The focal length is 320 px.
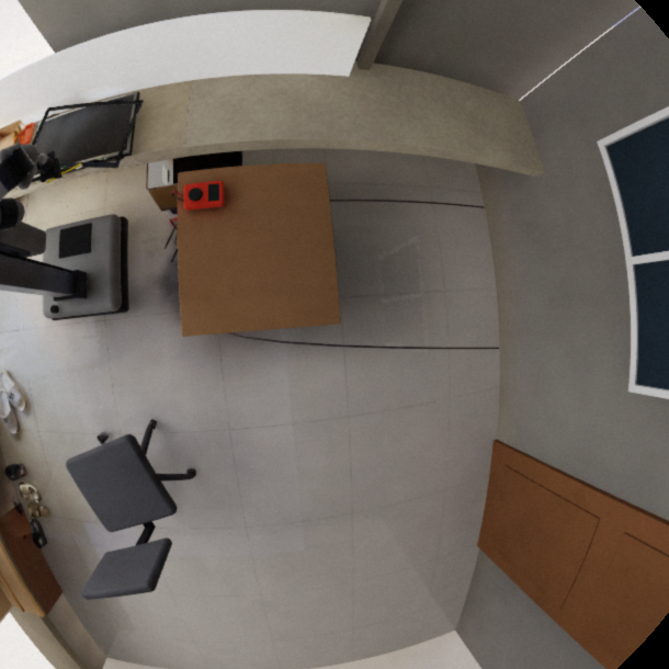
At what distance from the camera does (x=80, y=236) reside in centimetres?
112.8

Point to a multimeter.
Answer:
(199, 200)

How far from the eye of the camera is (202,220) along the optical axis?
3.030 ft

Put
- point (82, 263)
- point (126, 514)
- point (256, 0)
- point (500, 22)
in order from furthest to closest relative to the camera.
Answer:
point (82, 263) → point (126, 514) → point (500, 22) → point (256, 0)

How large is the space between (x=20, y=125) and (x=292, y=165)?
1259mm

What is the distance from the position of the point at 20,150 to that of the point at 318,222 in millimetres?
884

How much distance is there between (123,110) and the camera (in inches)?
31.08

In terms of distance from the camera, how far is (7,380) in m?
1.172

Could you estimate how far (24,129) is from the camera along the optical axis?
71.2cm

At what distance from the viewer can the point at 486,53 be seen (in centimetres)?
91.8

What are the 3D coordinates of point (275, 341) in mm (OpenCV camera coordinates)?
(-284, 35, 1539)

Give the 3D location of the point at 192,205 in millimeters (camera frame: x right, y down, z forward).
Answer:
(-440, -407, 885)

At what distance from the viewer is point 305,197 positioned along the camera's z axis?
3.258 ft

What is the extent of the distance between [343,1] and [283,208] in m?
0.831

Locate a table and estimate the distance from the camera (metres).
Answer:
(288,246), 0.988 metres

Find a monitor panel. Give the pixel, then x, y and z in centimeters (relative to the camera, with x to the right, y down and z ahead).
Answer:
(84, 131), at (-90.5, -76.2, 76.0)

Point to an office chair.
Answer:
(120,492)

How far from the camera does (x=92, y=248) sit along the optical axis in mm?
1153

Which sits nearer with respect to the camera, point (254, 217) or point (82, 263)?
point (254, 217)

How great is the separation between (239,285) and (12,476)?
6.611 feet

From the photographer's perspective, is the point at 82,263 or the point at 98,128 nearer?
the point at 98,128
